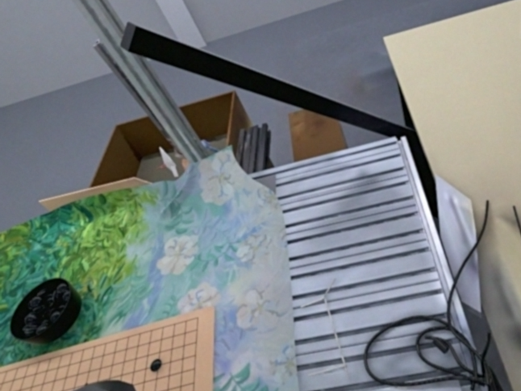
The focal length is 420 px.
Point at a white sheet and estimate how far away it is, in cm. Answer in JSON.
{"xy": [461, 210], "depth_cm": 81.7}
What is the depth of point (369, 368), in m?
0.635
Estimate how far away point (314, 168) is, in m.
0.960
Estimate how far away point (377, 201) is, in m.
0.843
